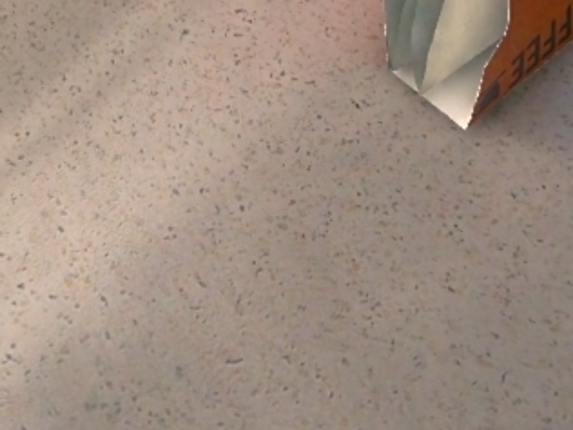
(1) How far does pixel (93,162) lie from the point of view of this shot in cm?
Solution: About 67.8 centimeters
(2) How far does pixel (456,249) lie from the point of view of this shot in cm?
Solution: About 64.7 centimeters
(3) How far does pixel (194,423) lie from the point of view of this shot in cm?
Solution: About 60.6 centimeters
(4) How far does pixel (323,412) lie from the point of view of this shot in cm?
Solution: About 60.7 centimeters
